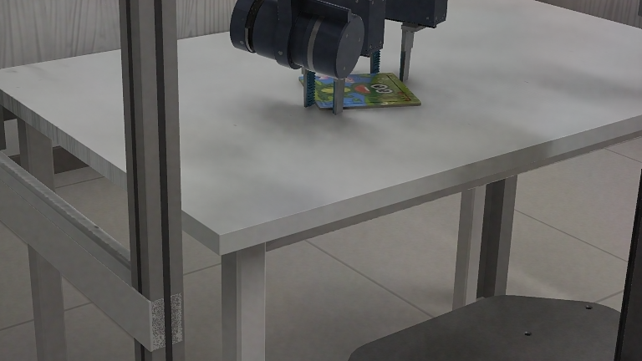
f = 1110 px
Please report the distance between the lens and the frog puzzle board located at <396, 82>.
1: 4.1m
2: 1.7m
3: 2.6m
-> 2
Is point <490, 2> less than 1m from the camera?
1: No
2: Yes
-> 1
Does the gap between the lens and point <555, 157> exceed 3m?
1: Yes
2: No
-> 2
how far away is point <79, 331> from the camera in this shot
1: 6.4m
2: 3.9m
3: 1.5m
4: 2.4m
-> 4
Along the viewing direction, how far away is point <509, 267>?
1: 1.6m
2: 2.8m
3: 1.0m
-> 2
Quick check: how far is the frog puzzle board located at <396, 82> from point <79, 331>?
1: 1.1m
2: 0.4m
3: 0.7m
-> 1
Given point <420, 206> and point <214, 55>, return the one closer to the camera.
1: point <420, 206>
2: point <214, 55>
-> 2
how far away is point <68, 146> from the camera in this shot
1: 0.1m
2: 0.3m
3: 1.4m
4: 0.7m
-> 3
